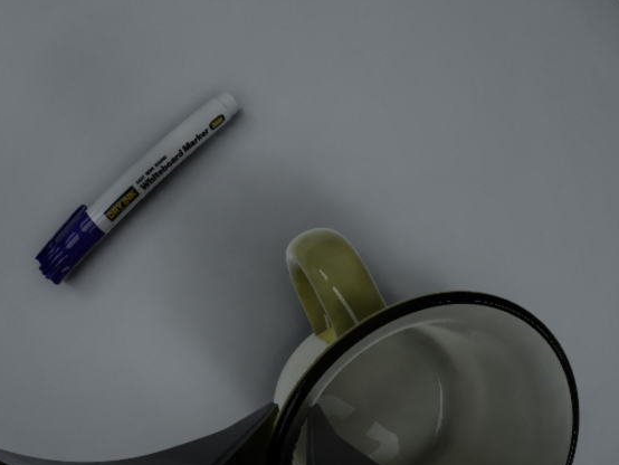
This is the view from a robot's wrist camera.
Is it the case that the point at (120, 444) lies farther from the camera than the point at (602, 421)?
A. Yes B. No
B.
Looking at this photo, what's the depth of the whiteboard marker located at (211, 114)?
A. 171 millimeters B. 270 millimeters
A.
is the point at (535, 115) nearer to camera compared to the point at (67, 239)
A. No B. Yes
A.
